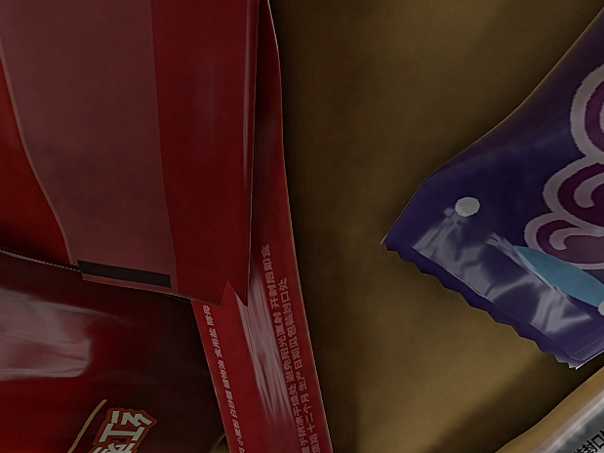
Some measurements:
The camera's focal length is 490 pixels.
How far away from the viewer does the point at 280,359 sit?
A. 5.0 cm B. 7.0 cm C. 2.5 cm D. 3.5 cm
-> B. 7.0 cm
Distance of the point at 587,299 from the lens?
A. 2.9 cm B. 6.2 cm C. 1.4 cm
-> B. 6.2 cm
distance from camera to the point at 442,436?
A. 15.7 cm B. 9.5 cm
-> B. 9.5 cm
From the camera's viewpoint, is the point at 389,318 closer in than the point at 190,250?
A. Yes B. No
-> B. No
